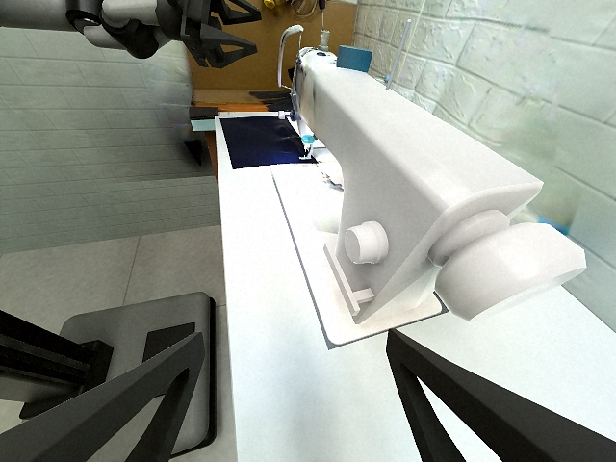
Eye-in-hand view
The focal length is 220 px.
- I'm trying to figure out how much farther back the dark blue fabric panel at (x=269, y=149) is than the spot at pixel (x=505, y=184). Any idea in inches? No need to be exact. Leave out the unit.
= 16
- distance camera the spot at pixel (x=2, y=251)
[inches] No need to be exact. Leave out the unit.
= 43
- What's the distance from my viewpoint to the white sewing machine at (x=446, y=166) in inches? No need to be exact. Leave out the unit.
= 6
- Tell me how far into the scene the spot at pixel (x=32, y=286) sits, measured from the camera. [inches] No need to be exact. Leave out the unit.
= 40
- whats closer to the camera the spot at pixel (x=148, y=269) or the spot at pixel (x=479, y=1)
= spot at pixel (x=479, y=1)
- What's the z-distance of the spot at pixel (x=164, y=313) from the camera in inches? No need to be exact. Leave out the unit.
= 32
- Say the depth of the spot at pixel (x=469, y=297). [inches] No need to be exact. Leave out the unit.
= 5
